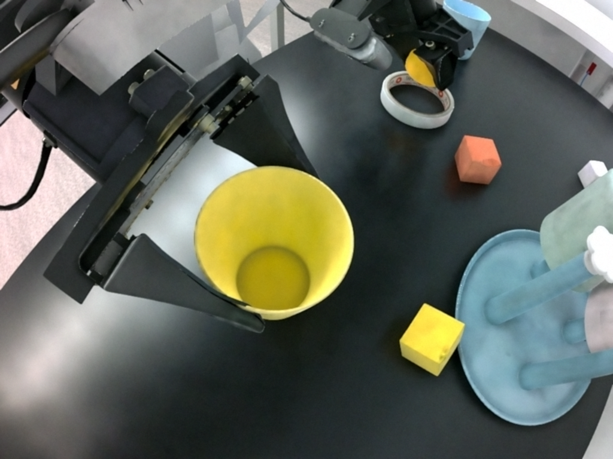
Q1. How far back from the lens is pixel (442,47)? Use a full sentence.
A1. Pixel (442,47) has a depth from the camera of 0.222 metres.

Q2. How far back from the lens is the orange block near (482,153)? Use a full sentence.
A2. The orange block near (482,153) has a depth from the camera of 0.268 metres.

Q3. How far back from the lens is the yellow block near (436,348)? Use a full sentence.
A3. The yellow block near (436,348) has a depth from the camera of 0.184 metres.

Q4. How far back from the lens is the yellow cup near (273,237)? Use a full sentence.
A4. The yellow cup near (273,237) has a depth from the camera of 0.216 metres.

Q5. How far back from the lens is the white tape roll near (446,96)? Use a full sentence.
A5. The white tape roll near (446,96) has a depth from the camera of 0.334 metres.

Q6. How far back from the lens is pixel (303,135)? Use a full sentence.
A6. Pixel (303,135) has a depth from the camera of 0.319 metres.

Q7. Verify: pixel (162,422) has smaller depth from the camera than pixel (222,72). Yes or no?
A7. no

